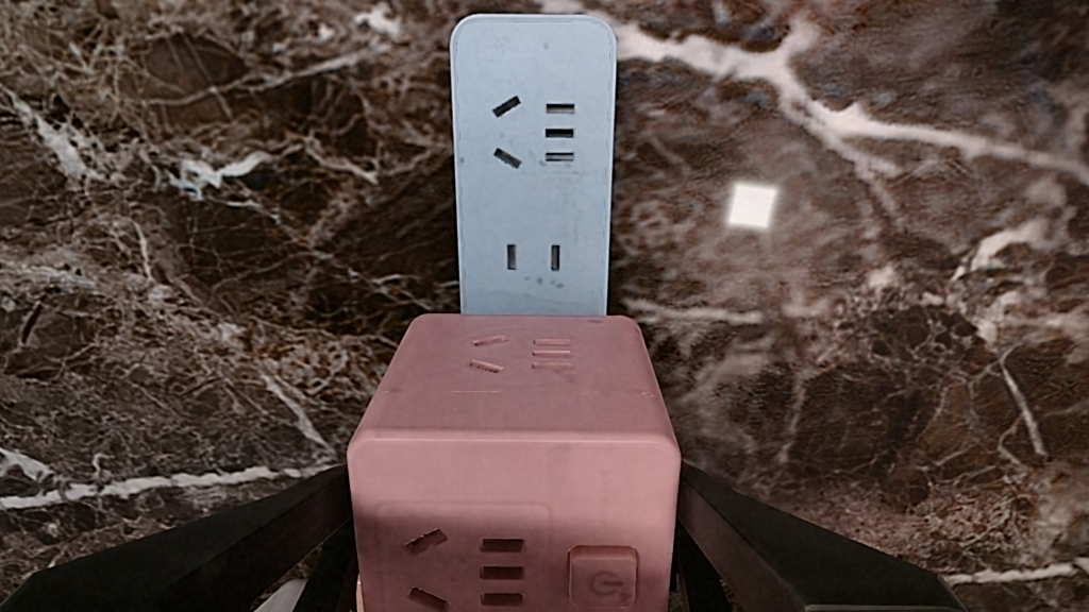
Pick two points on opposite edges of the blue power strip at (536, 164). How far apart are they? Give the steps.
Physical size ≈ 4.3 cm
Edges: (455, 163), (612, 165)
Size in the image = sqrt((612 - 455)^2 + (165 - 163)^2) = 157 px
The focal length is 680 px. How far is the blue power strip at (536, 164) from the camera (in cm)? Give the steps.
Depth = focal length * physical size / size in the image = 680 * 4.3 / 157 = 18.6 cm
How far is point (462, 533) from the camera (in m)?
0.126
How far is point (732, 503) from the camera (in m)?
0.111
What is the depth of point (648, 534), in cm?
12.6
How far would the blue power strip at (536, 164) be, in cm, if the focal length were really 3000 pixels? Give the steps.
Depth = focal length * physical size / size in the image = 3000 * 4.3 / 157 = 82.2 cm
